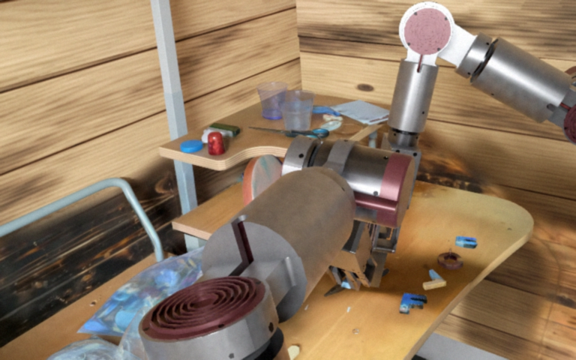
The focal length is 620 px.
**Question:** Is the camera closer to the clear plastic cup at (x=301, y=112) than to the spot at (x=316, y=171)?
A) Yes B) No
**Answer:** B

**Question:** Is the camera closer to the blue bottle cap at (x=190, y=144) than to the spot at (x=574, y=102)?
A) No B) Yes
**Answer:** A

**Question:** Is the camera closer to the spot at (x=305, y=289) than to the spot at (x=234, y=328)?
A) No B) Yes
**Answer:** A

